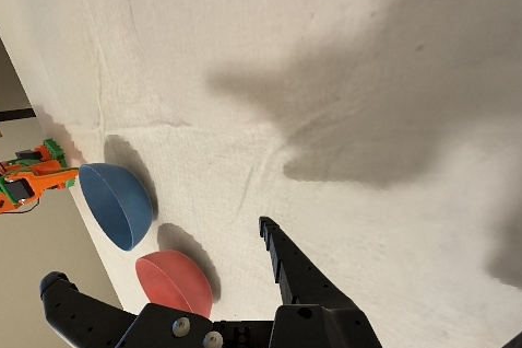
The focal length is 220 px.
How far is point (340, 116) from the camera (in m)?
0.12
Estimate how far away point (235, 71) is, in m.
0.15
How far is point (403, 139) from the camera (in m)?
0.11
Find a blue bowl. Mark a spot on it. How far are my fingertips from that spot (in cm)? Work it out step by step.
Where the fingertips would meet: pixel (237, 219), depth ≈ 13.8 cm
Blue bowl: pixel (113, 211), depth ≈ 34.7 cm
Ahead = object depth - fingertip depth = 34.7 - 13.8 = 20.9 cm
Right of the fingertips ≈ -19.1 cm
Down from the fingertips ≈ 2.1 cm
Straight-line distance = √(ahead² + right² + down²) = √(20.9² + (-19.1)² + 2.1²) = 28.4 cm
